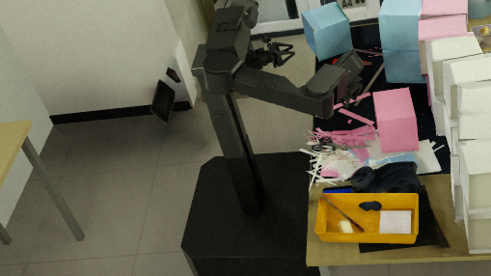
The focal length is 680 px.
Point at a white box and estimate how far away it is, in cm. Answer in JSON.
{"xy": [454, 44], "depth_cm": 222.1}
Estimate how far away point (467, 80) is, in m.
2.078
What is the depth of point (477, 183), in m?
1.835
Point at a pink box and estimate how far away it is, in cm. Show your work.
Position in the image: (396, 116)
Opposite edges: (391, 89), (400, 151)
Size in the image = √((400 − 391)² + (151 − 89)²) = 63 px
True size ≈ 21.3 cm
Depth = focal length × true size ÷ size in the image = 680 × 21.3 ÷ 63 = 229.9 cm
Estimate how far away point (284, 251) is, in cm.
282.0
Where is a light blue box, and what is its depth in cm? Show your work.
Position in the image: (318, 26)
Opposite edges: (319, 6), (336, 54)
Size in the image = √((336 − 319)² + (54 − 6)²) = 51 px
True size ≈ 21.5 cm
Depth = focal length × true size ÷ size in the image = 680 × 21.5 ÷ 51 = 286.7 cm
